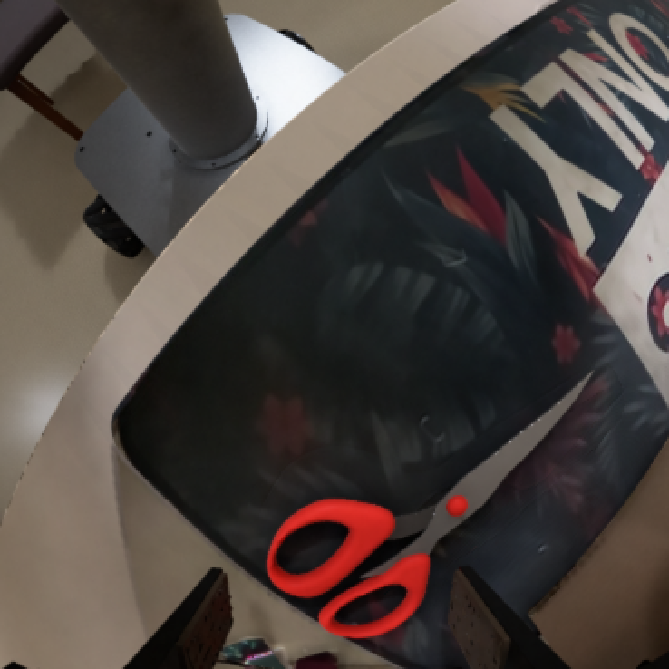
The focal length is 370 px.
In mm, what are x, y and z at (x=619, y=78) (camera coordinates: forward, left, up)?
(129, -160, 146)

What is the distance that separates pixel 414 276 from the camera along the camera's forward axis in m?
0.129

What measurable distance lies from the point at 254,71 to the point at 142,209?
0.342m

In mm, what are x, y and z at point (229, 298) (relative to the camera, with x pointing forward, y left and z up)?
(130, 38, 13)

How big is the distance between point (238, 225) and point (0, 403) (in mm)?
1349

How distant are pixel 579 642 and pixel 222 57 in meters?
0.603

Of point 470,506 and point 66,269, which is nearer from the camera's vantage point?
point 470,506

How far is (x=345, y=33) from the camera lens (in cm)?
87.6

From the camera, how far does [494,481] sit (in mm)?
124

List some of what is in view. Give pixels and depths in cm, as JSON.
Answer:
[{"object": "red handled scissors", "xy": [354, 515], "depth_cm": 11.9}, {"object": "dark green scrap", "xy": [243, 648], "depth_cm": 12.9}]

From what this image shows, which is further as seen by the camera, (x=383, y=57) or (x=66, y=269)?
(x=66, y=269)

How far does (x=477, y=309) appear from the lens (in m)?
0.129

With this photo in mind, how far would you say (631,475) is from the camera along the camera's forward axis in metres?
0.128

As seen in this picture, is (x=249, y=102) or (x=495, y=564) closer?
(x=495, y=564)

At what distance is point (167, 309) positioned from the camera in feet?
0.432

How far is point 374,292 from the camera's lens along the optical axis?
0.129 metres

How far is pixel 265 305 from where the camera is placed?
5.10 inches

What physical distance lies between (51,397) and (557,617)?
48.13 inches
